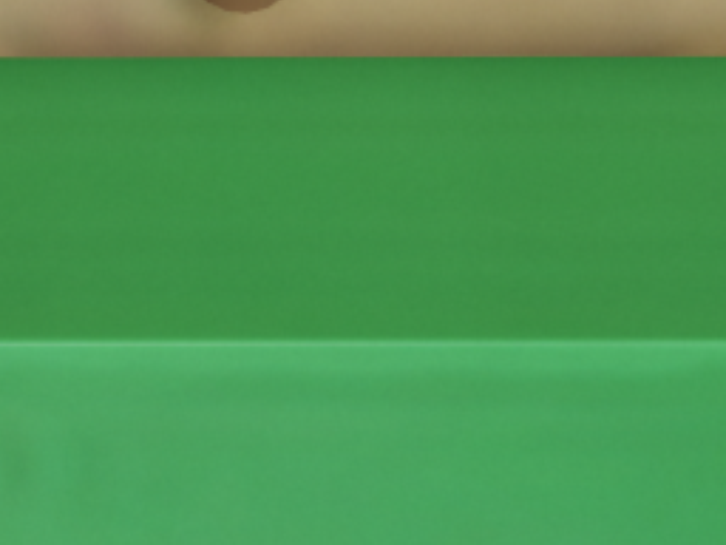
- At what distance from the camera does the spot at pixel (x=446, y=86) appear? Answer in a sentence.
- The z-distance from the camera to the spot at pixel (x=446, y=86) is 13.7 centimetres.
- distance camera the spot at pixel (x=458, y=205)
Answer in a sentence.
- The picture puts the spot at pixel (x=458, y=205) at a depth of 12.6 centimetres.
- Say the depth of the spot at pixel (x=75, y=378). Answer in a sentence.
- The camera depth at the spot at pixel (x=75, y=378) is 11.7 centimetres.
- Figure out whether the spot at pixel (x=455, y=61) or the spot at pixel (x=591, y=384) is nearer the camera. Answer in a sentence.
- Comparing how far the spot at pixel (x=591, y=384) and the spot at pixel (x=455, y=61) are from the camera, the nearer is the spot at pixel (x=591, y=384).
